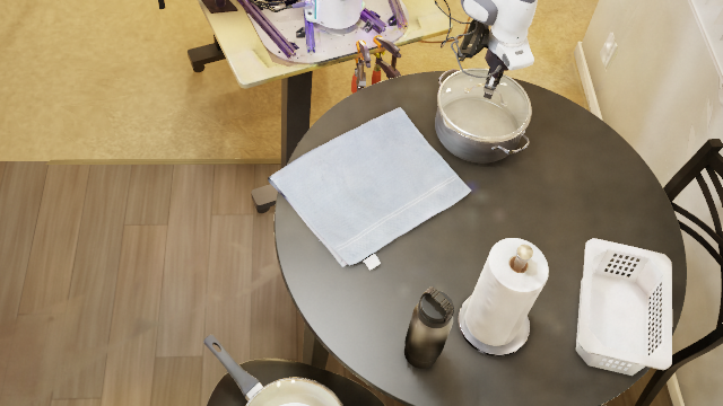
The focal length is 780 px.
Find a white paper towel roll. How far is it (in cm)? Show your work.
Pixel: (491, 302)
Opposite edges: (479, 278), (532, 305)
Size in pixels = sqrt((532 - 479)^2 + (305 - 278)^2) = 59 px
Physical size ≈ 12.5 cm
Distance = focal length * physical size / size in pixels = 780 * 12.5 / 59 = 165.3 cm
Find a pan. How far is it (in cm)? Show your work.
Pixel: (243, 377)
Opposite edges: (210, 335), (255, 393)
Size in pixels = sqrt((255 - 210)^2 + (393 - 335)^2) = 73 px
Physical size ≈ 18.4 cm
Distance = focal length * physical size / size in pixels = 780 * 18.4 / 73 = 196.6 cm
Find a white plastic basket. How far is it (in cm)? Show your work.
Pixel: (604, 328)
Opposite edges: (622, 373), (632, 247)
Size in pixels = sqrt((632 - 622)^2 + (373 - 247)^2) = 126 px
Physical size ≈ 29.9 cm
Distance = focal length * physical size / size in pixels = 780 * 29.9 / 126 = 185.1 cm
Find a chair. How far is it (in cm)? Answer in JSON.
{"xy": [695, 350], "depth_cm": 207.5}
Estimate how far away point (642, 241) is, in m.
2.020
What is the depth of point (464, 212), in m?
2.026
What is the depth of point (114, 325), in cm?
257.4
